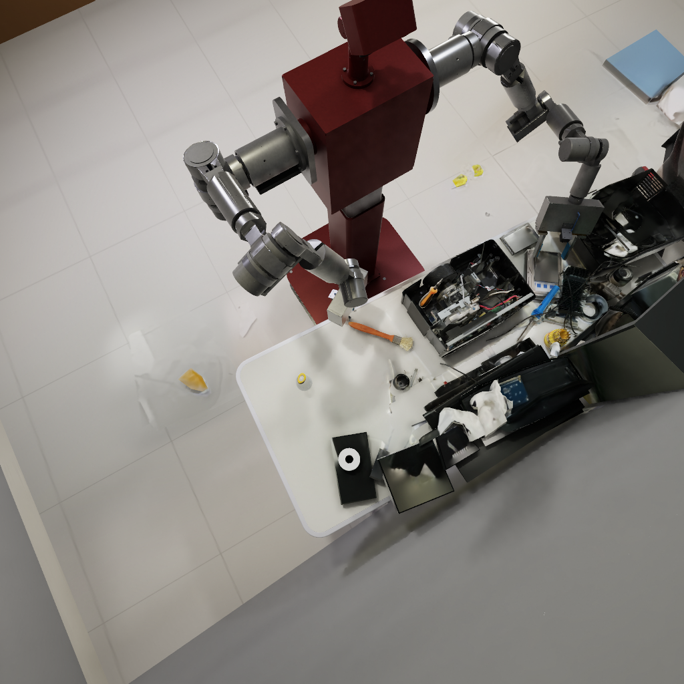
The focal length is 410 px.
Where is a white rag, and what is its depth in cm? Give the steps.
Pixel: (493, 413)
Endpoints: (480, 392), (504, 424)
Apparent size = √((504 - 480)² + (424 - 392)²) = 40 px
Real size ≈ 9.7 cm
Depth = focal length · real size / apparent size = 410 · 9.7 / 40 = 99.4 cm
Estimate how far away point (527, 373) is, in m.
1.104
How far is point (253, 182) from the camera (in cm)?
88.6
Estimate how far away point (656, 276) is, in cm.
122.3
